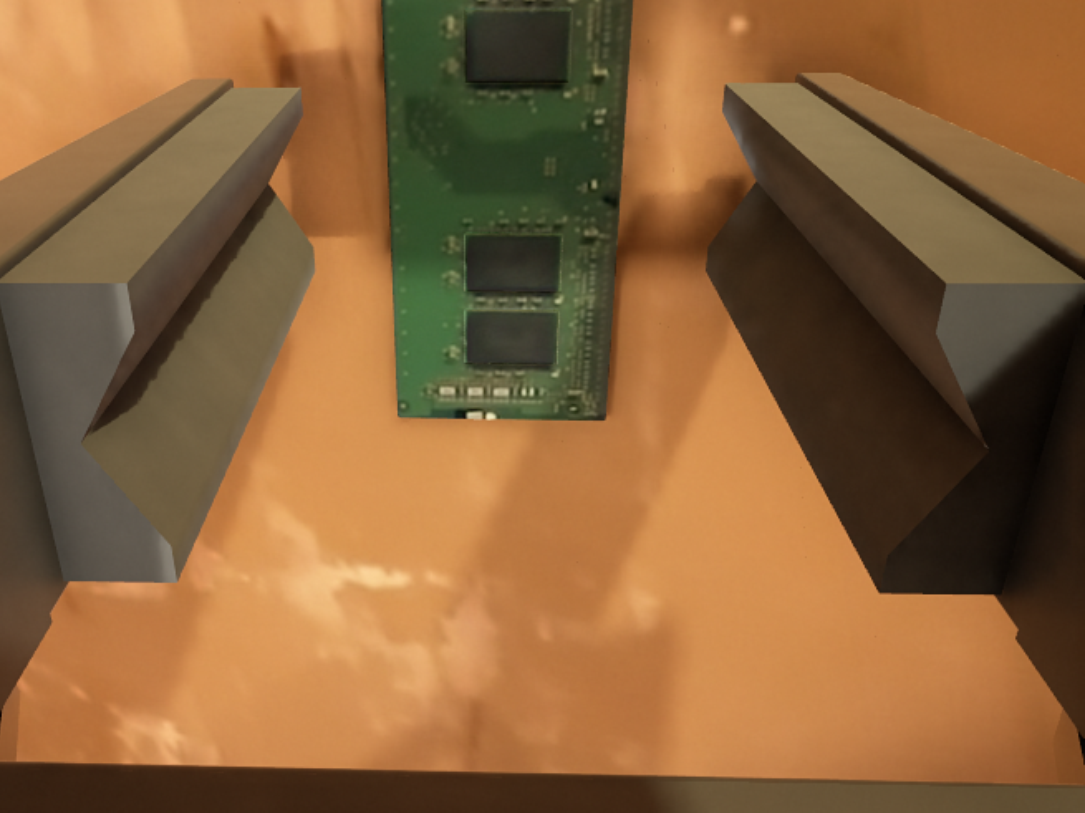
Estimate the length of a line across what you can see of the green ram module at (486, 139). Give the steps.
Real size ≈ 2.9 cm
Edges: (385, 139), (624, 139)
Size in the image = 624 - 385 = 239 px
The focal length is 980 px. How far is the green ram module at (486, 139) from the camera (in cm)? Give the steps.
Depth = focal length * real size / size in the image = 980 * 2.9 / 239 = 11.9 cm
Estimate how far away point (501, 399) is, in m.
0.133
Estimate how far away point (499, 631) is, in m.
0.153
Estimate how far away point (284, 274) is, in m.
0.101
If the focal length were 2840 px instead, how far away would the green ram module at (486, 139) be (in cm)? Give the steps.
Depth = focal length * real size / size in the image = 2840 * 2.9 / 239 = 34.5 cm
